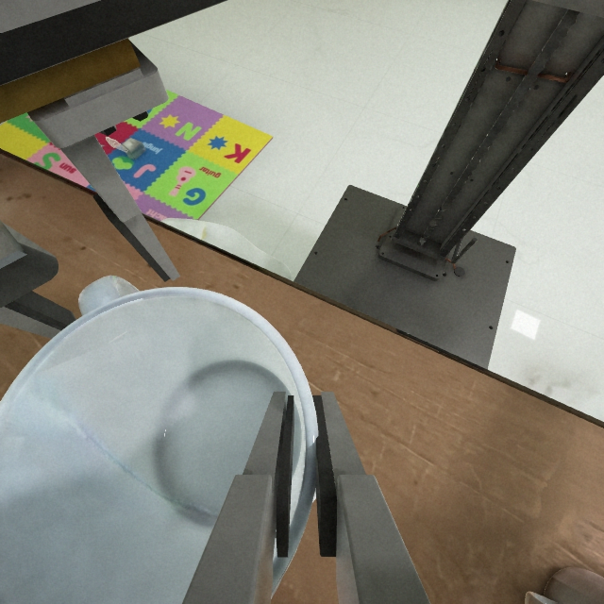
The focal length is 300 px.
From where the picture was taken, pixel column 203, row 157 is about 56.2 in away.
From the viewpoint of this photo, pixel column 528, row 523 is 11.8 in away.
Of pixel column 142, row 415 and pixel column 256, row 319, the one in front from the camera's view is pixel column 256, row 319.
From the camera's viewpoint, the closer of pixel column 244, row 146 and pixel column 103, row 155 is pixel column 103, row 155.
